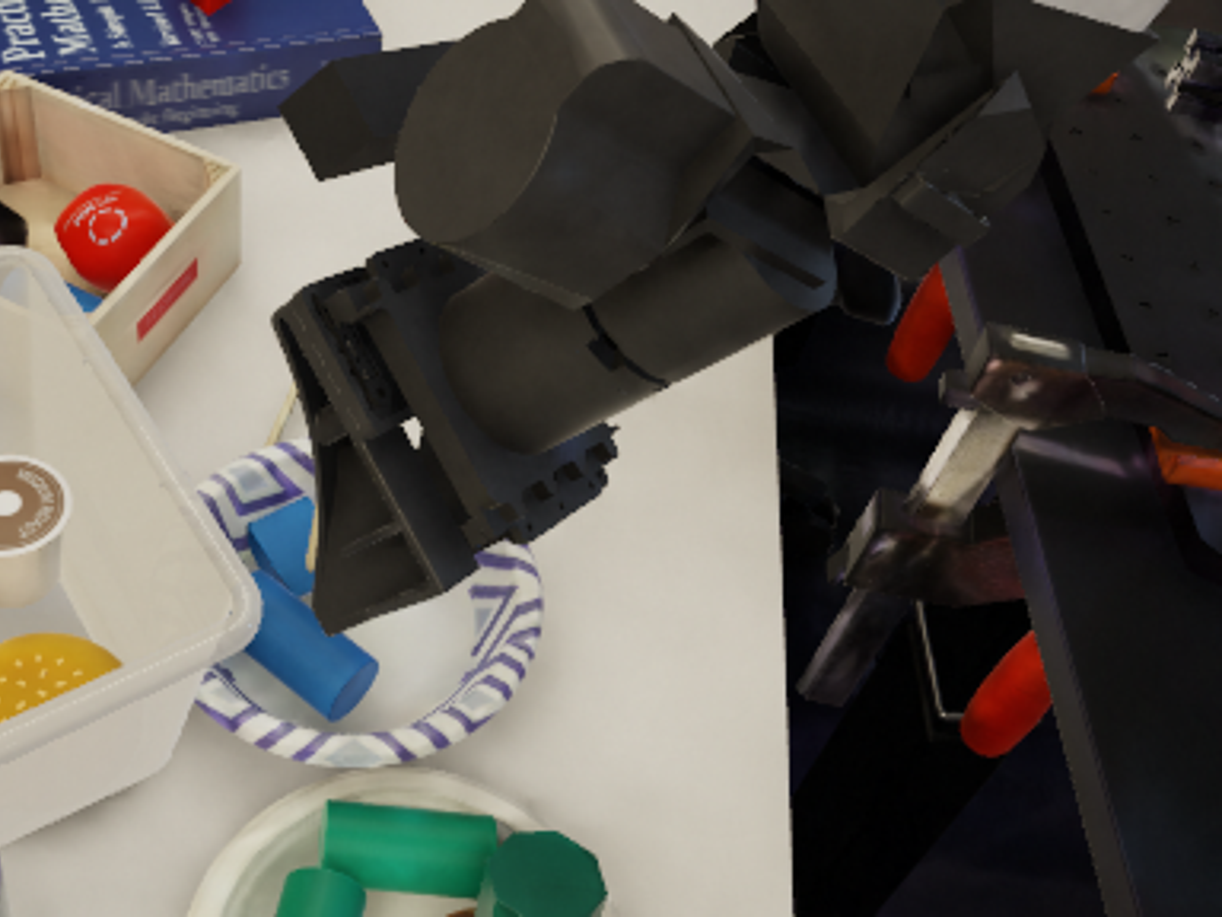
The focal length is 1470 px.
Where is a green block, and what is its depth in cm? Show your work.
Position in the image: (405, 864)
Endpoints: (402, 894), (410, 806)
Apparent span = sqrt((410 - 402)**2 + (894 - 806)**2) = 88 px
Real span ~ 2.9 cm
Distance = focal length * real span / apparent span = 1470 * 2.9 / 88 = 48.4 cm
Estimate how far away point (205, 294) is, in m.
0.697
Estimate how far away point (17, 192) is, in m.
0.735
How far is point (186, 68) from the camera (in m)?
0.754
